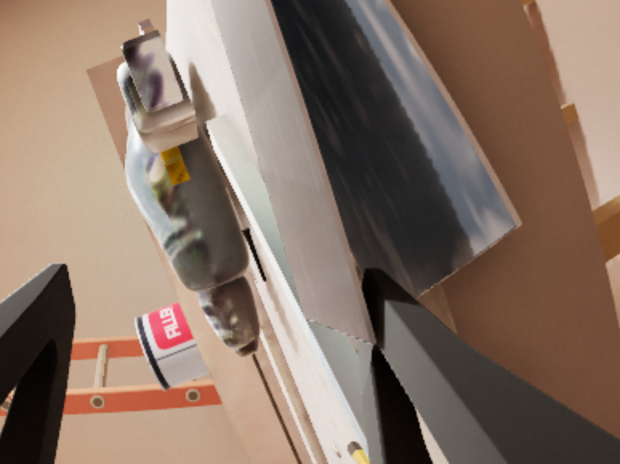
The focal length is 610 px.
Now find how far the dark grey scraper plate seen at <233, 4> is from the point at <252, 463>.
667 millimeters
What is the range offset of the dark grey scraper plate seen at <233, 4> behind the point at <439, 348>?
64 millimeters
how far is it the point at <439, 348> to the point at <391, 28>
47 millimeters
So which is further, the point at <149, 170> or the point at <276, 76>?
the point at <149, 170>
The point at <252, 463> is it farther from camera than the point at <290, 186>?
yep
